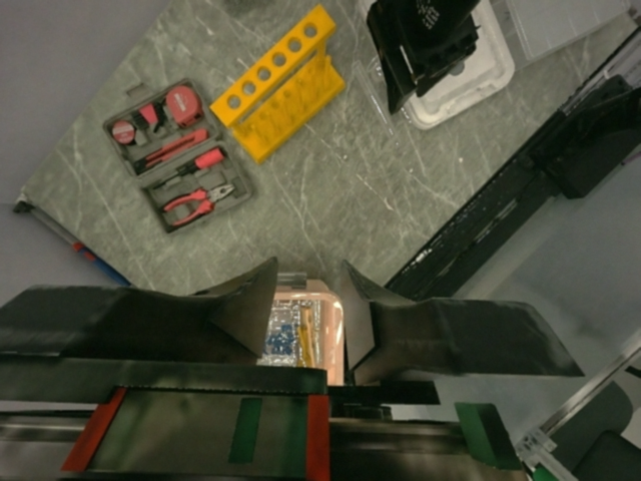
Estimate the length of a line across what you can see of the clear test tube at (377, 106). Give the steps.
Actual span ≈ 18.1 cm
Edges: (355, 62), (398, 147)
Apparent span = √((398 − 355)² + (147 − 62)²) = 95 px
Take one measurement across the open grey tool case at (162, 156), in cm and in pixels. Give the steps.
Actual span ≈ 20.3 cm
Edges: (129, 174), (220, 127)
Apparent span = √((220 − 129)² + (174 − 127)²) = 102 px
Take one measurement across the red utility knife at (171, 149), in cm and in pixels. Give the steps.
Actual span ≈ 16.2 cm
Edges: (135, 169), (208, 131)
Apparent span = √((208 − 135)² + (169 − 131)²) = 82 px
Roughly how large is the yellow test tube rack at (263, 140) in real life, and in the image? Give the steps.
Actual span ≈ 22.7 cm
Edges: (233, 135), (325, 51)
Apparent span = √((325 − 233)² + (135 − 51)²) = 125 px
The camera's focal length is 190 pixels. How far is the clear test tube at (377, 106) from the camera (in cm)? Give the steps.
Depth = focal length × actual span / apparent span = 190 × 18.1 / 95 = 36.2 cm
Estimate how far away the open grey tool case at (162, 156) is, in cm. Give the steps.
Depth = focal length × actual span / apparent span = 190 × 20.3 / 102 = 37.8 cm
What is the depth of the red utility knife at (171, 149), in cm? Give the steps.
Depth = focal length × actual span / apparent span = 190 × 16.2 / 82 = 37.5 cm
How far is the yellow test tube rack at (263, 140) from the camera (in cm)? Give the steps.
Depth = focal length × actual span / apparent span = 190 × 22.7 / 125 = 34.5 cm
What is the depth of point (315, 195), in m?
0.397
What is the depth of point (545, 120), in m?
0.390
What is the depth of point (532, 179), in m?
0.399
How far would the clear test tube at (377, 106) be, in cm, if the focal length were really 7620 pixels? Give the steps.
Depth = focal length × actual span / apparent span = 7620 × 18.1 / 95 = 1451.8 cm
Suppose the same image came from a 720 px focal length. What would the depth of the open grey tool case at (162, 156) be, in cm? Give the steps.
Depth = focal length × actual span / apparent span = 720 × 20.3 / 102 = 143.3 cm
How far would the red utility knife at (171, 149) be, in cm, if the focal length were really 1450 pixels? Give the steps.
Depth = focal length × actual span / apparent span = 1450 × 16.2 / 82 = 286.5 cm
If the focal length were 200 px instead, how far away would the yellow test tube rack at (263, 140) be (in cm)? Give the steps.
Depth = focal length × actual span / apparent span = 200 × 22.7 / 125 = 36.3 cm
